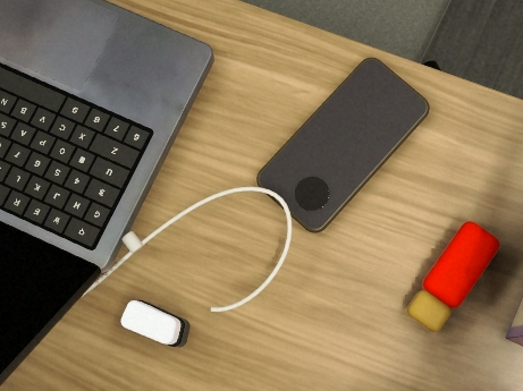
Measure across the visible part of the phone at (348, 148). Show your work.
Real span ≈ 7.5 cm
Edge pixels: (312, 115), (375, 173)
Span in the image = √((375 − 312)² + (173 − 115)²) = 86 px
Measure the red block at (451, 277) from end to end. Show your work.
Real span ≈ 9.4 cm
Edge pixels: (419, 324), (485, 230)
Span in the image = √((485 − 419)² + (324 − 230)²) = 115 px
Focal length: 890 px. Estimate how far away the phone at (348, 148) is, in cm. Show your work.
Depth = focal length × real span / span in the image = 890 × 7.5 / 86 = 77.6 cm
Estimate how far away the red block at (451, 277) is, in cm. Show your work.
Depth = focal length × real span / span in the image = 890 × 9.4 / 115 = 72.7 cm
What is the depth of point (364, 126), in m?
0.774
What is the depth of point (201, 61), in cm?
77.8
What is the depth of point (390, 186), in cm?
77.3
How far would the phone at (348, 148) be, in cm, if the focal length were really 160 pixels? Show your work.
Depth = focal length × real span / span in the image = 160 × 7.5 / 86 = 14.0 cm
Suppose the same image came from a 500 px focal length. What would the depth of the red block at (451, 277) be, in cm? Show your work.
Depth = focal length × real span / span in the image = 500 × 9.4 / 115 = 40.9 cm
